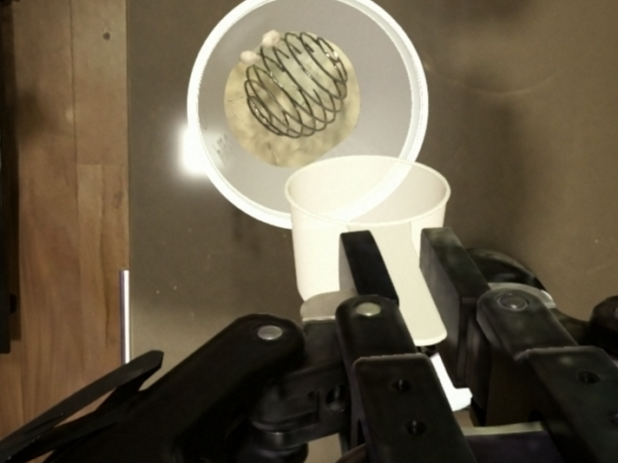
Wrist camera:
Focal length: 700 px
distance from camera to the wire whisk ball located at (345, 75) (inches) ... 13.7
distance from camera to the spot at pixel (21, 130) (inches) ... 50.0
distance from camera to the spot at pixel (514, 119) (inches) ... 15.8
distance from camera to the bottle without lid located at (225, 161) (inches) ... 12.1
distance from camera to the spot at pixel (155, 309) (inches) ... 15.9
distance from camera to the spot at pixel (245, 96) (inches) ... 14.9
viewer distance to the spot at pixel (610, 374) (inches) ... 3.8
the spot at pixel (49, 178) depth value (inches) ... 50.9
